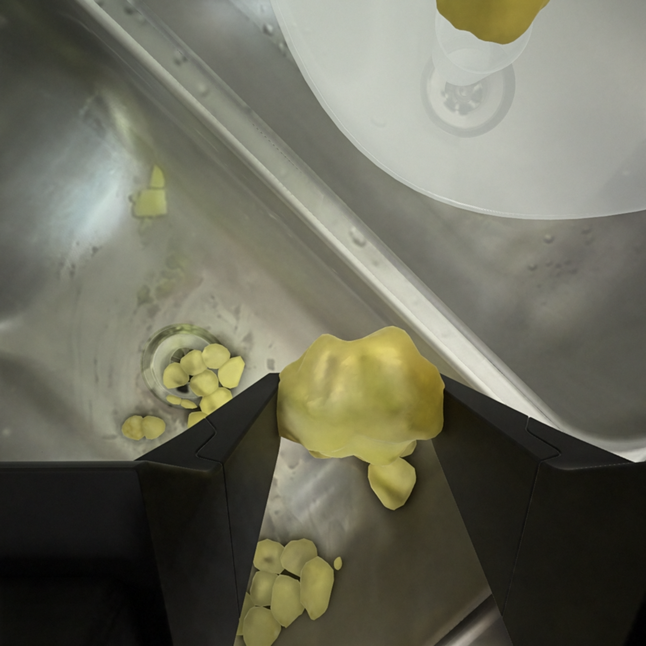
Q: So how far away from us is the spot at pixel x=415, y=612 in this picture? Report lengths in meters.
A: 0.231
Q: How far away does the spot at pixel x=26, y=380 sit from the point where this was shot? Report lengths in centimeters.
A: 33.9
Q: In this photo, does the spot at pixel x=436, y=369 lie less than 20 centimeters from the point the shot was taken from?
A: yes
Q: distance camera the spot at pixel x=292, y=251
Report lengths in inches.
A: 11.8
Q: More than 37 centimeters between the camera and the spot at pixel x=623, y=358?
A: no
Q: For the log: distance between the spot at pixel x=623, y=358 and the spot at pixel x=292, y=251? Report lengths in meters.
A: 0.238
